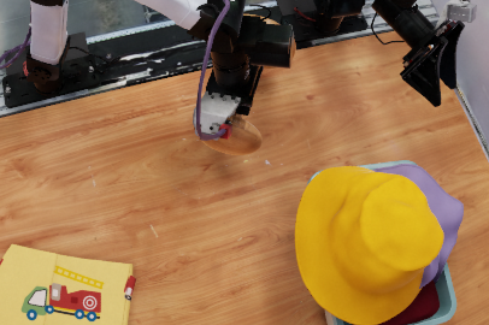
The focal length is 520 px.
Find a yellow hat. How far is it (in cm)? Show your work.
Pixel: (357, 217)
Edge pixels: (327, 311), (394, 174)
Size in the image = √((394 − 327)² + (311 − 174)²) = 153 px
Physical size ≈ 22.3 cm
Depth = focal length × physical size / size in the image = 520 × 22.3 / 153 = 75.8 cm
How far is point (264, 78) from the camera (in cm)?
107.9
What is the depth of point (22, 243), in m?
0.827
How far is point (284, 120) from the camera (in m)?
1.047
